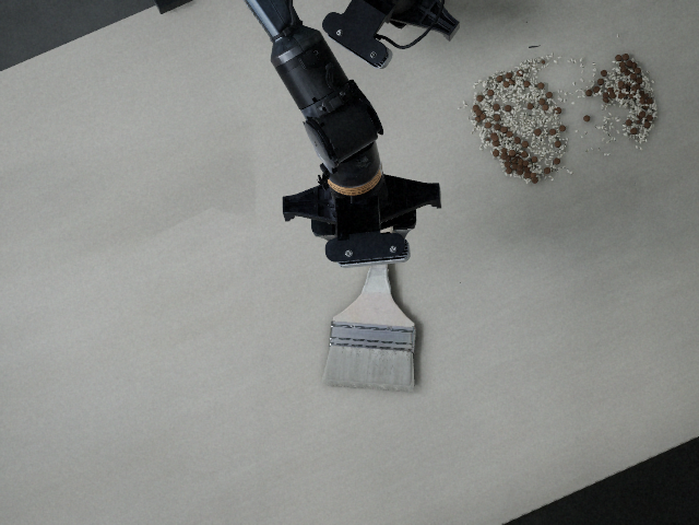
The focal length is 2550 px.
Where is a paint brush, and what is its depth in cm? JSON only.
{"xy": [362, 360], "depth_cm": 278.9}
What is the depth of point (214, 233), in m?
2.846
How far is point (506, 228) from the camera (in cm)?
283.8
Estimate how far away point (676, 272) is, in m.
2.818
